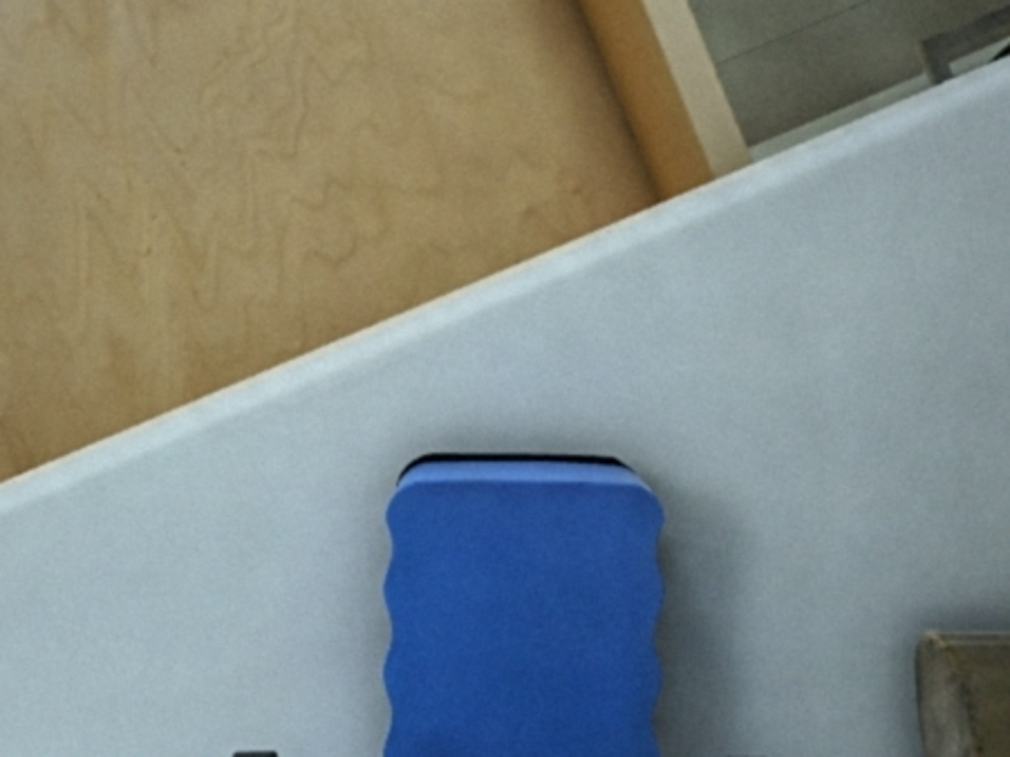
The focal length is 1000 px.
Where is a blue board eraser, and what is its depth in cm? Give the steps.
Position in the image: (484, 650)
Opposite edges: (385, 740), (655, 742)
Size in the image = sqrt((655 - 385)^2 + (742 - 740)^2) = 270 px
True size ≈ 5.1 cm
Distance = focal length * true size / size in the image = 1000 * 5.1 / 270 = 18.9 cm
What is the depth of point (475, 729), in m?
0.188
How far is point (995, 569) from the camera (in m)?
0.210
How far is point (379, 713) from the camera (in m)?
0.211
